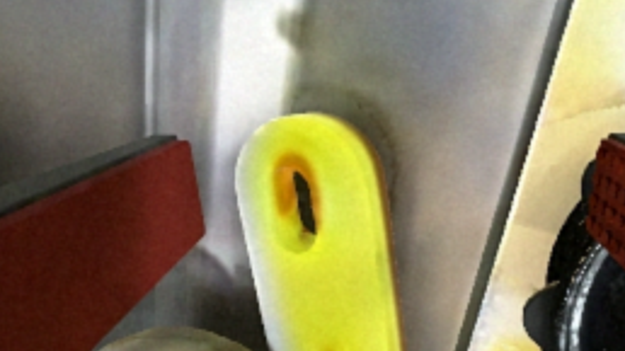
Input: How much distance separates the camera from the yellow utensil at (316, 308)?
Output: 3.8 inches
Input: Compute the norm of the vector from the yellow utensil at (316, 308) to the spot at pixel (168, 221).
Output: 1.3 inches
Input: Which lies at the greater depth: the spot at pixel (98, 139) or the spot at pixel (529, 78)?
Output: the spot at pixel (98, 139)
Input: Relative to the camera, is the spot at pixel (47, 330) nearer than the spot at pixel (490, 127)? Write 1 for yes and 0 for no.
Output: 1
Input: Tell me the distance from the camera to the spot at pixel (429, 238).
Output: 3.6 inches
